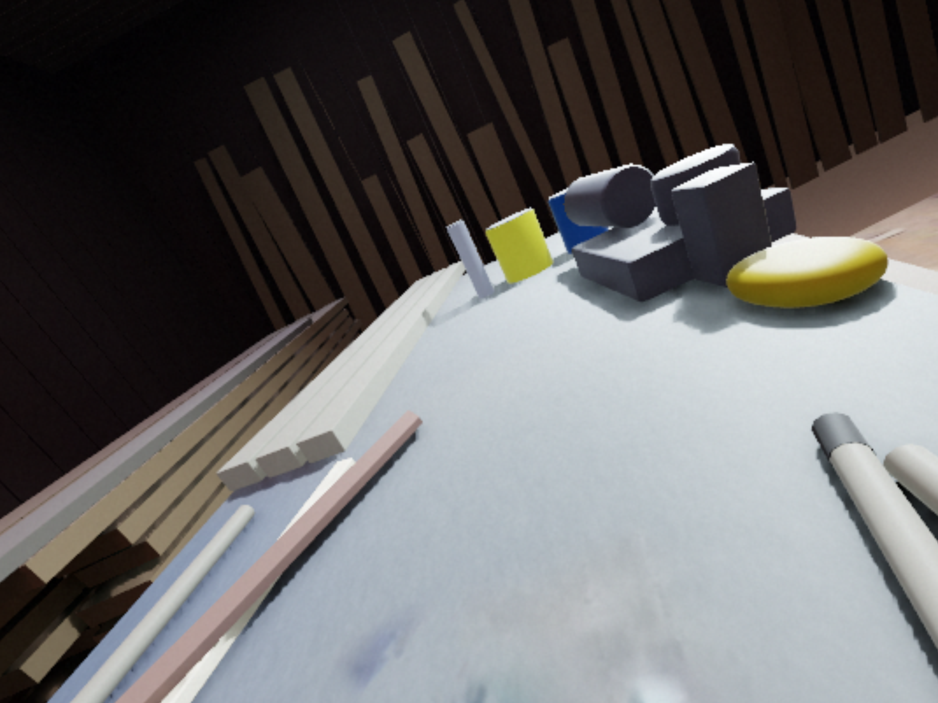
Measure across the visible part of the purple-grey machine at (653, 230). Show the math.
True size ≈ 26.7 cm
Opposite edges: (573, 247), (792, 201)
Apparent size = √((792 - 573)² + (247 - 201)²) = 224 px
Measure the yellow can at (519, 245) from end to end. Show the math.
True size ≈ 11.1 cm
Opposite edges: (509, 220), (533, 275)
Apparent size = √((533 - 509)² + (275 - 220)²) = 60 px
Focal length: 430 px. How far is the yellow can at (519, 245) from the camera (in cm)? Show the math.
Depth = focal length × true size / apparent size = 430 × 11.1 / 60 = 79.5 cm
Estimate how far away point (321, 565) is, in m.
0.308
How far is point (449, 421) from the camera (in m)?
0.426
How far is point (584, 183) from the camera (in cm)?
65.7
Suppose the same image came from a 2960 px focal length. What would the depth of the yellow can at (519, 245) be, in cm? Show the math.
Depth = focal length × true size / apparent size = 2960 × 11.1 / 60 = 547.6 cm
